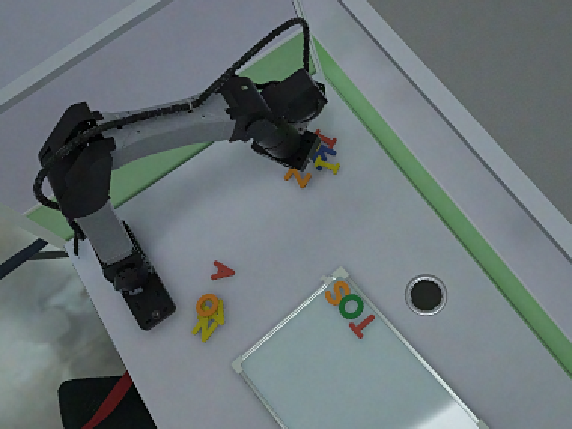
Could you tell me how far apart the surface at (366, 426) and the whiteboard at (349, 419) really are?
About 2.8 cm.
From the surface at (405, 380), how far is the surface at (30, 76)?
About 72.4 cm.
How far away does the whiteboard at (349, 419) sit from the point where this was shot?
About 113.1 cm.
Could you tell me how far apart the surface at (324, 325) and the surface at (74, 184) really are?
About 49.9 cm.
